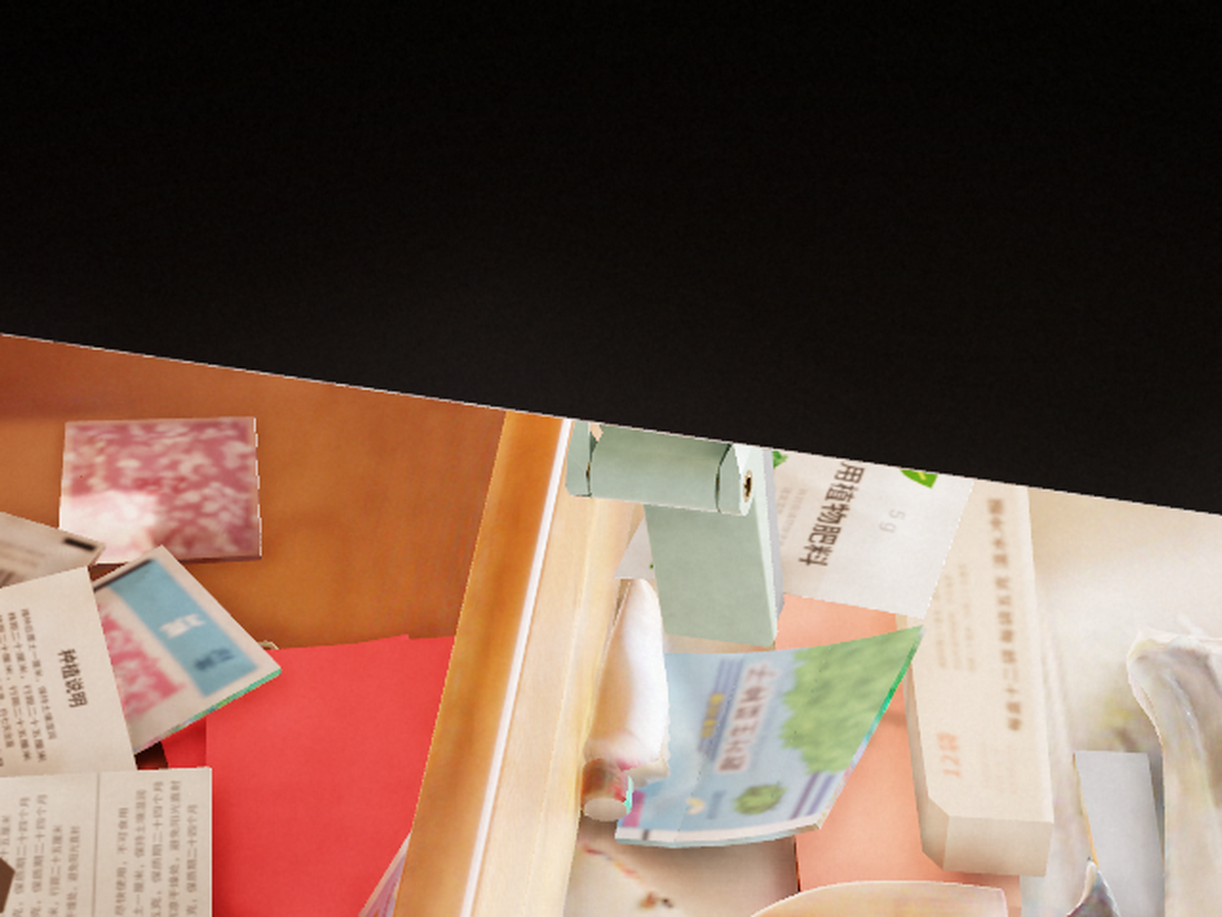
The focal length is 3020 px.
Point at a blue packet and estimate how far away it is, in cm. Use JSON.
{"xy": [779, 749], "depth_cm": 75.0}
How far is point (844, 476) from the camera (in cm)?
62.8
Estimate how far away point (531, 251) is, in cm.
25.2
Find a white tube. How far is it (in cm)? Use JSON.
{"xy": [629, 717], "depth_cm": 75.9}
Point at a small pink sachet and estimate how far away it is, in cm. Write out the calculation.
Location: (170, 467)
Edges: (61, 495), (257, 490)
Span in pixels = sqrt((257 - 61)**2 + (495 - 490)**2) = 196 px
Actual span ~ 5.3 cm
Depth = focal length * actual span / span in pixels = 3020 * 5.3 / 196 = 81.7 cm
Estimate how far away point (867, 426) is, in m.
0.255
